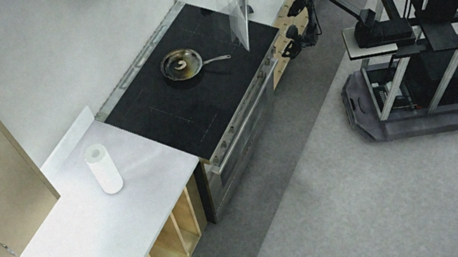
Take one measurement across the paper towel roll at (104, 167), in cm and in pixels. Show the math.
Real size ≈ 9.2 cm
Edge pixels: (94, 174), (113, 162)
Size in pixels = √((113 - 94)² + (174 - 162)²) = 22 px
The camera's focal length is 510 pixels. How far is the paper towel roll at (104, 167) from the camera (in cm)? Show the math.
Depth = focal length × real size / size in pixels = 510 × 9.2 / 22 = 213.3 cm
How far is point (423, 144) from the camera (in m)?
3.270
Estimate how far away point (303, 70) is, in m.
3.677
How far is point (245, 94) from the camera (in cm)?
255.7
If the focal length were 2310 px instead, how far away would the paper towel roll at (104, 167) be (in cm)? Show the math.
Depth = focal length × real size / size in pixels = 2310 × 9.2 / 22 = 966.0 cm
